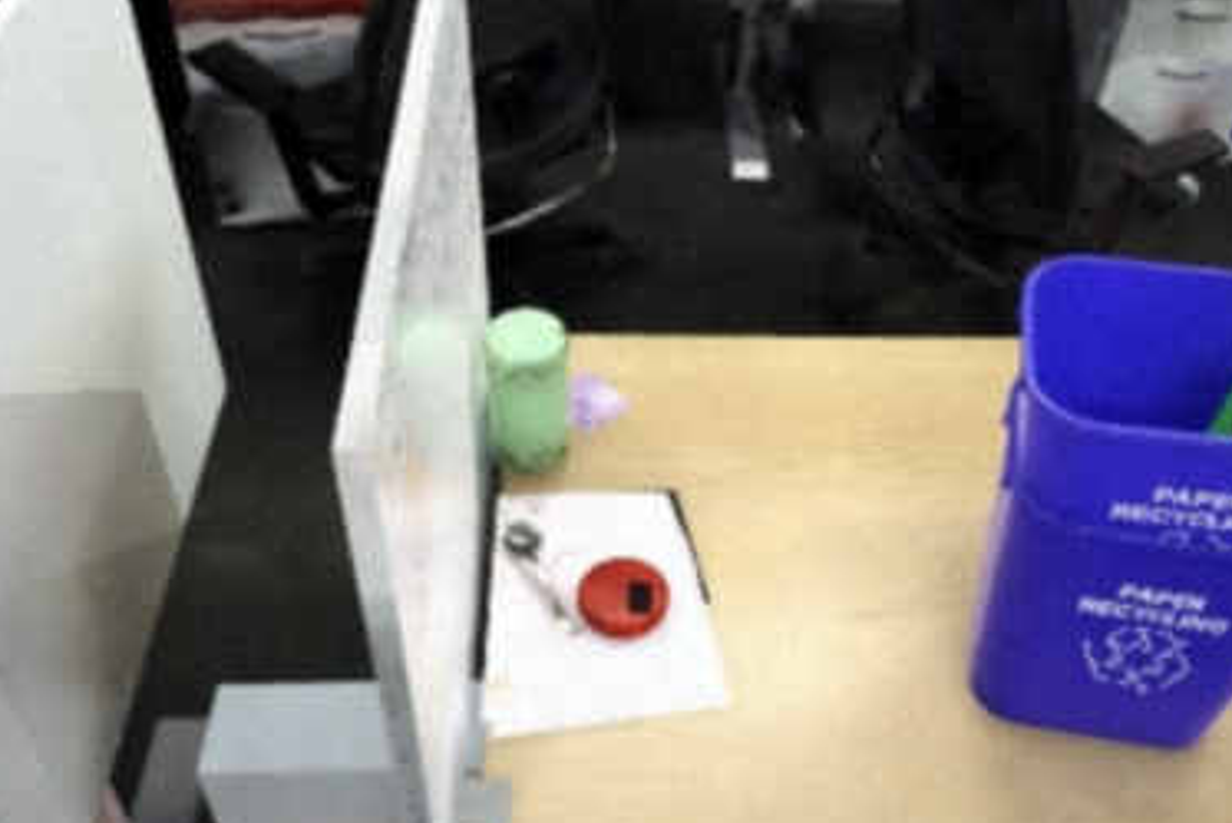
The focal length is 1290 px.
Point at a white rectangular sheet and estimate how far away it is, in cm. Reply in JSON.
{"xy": [582, 527], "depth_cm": 136.7}
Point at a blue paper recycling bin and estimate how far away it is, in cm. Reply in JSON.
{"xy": [1124, 666], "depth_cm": 113.7}
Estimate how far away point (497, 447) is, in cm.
140.8
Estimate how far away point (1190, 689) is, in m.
1.15
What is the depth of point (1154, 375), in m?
1.14
